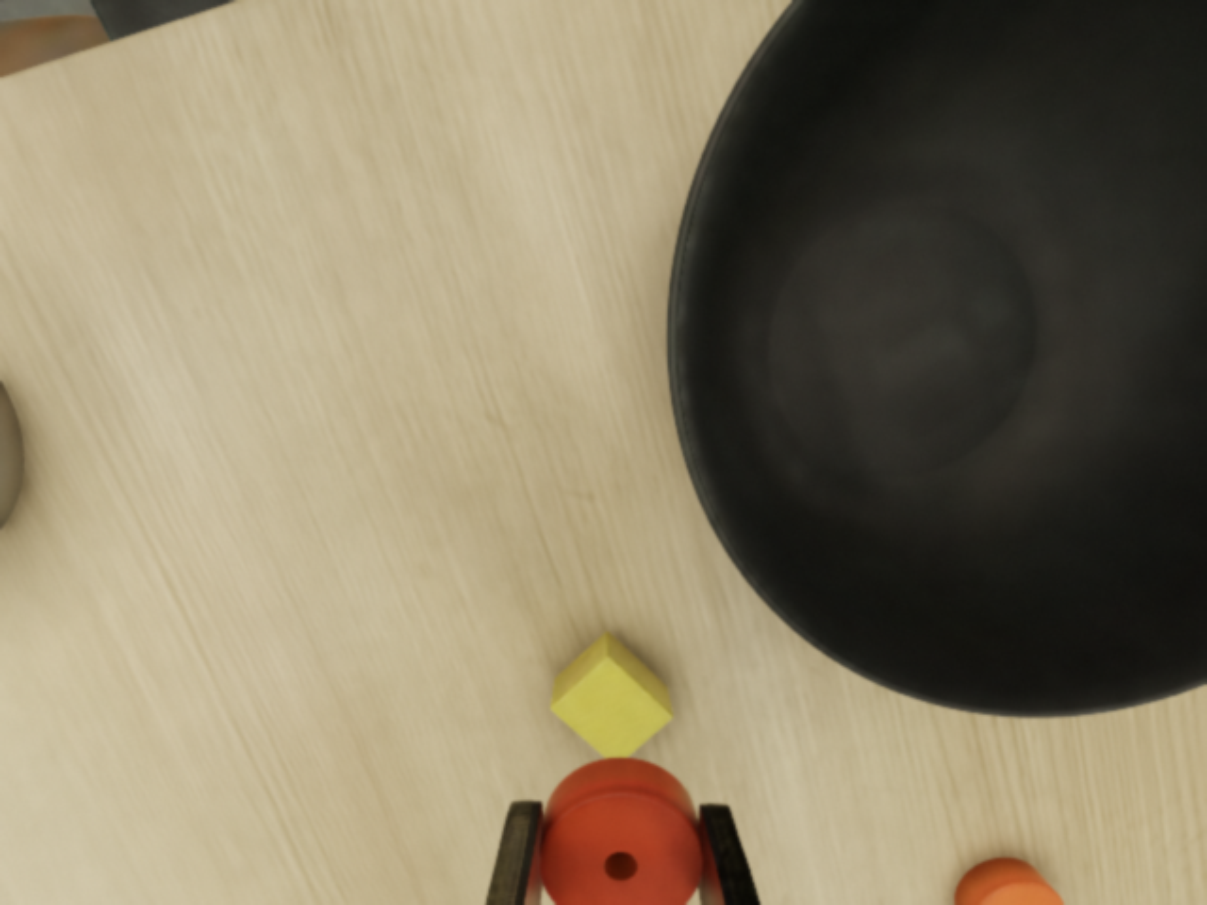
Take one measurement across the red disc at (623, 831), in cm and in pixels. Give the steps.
Actual size ≈ 3.4 cm
Opposite edges: (541, 831), (699, 831)
Size in the image = 699 − 541 = 158 px
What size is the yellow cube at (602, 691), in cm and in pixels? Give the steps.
Actual size ≈ 3.6 cm
Opposite edges: (572, 661), (649, 738)
Size in the image = √((649 − 572)² + (738 − 661)²) = 109 px
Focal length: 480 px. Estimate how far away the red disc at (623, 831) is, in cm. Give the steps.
Distance = focal length × actual size / size in the image = 480 × 3.4 / 158 = 10.3 cm
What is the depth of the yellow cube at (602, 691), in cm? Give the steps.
Distance = focal length × actual size / size in the image = 480 × 3.6 / 109 = 15.9 cm
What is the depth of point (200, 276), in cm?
15.5
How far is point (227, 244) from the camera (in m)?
0.154
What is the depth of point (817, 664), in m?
0.180
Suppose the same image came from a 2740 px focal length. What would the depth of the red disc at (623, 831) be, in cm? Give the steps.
Distance = focal length × actual size / size in the image = 2740 × 3.4 / 158 = 59.0 cm
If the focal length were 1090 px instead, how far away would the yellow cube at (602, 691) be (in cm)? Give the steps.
Distance = focal length × actual size / size in the image = 1090 × 3.6 / 109 = 36.0 cm
